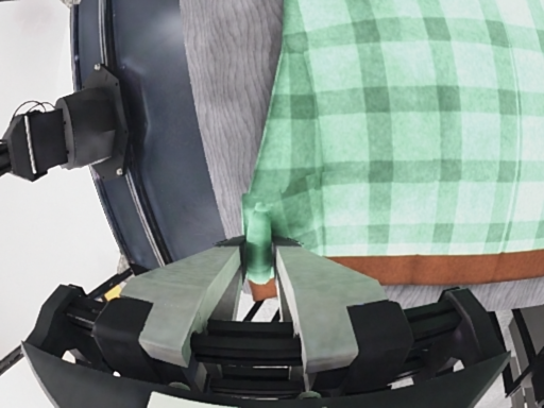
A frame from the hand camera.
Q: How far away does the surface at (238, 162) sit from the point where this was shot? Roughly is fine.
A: I'd say 7 inches.
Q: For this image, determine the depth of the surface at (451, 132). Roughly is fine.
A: 4 inches or so.
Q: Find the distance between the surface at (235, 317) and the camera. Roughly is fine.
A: Its depth is about 4 inches.
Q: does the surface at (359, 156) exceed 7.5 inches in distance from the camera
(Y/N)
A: N
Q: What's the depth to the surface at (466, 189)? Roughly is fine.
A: The surface at (466, 189) sits about 4 inches away.
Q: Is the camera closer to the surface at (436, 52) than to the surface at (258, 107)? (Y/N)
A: Y
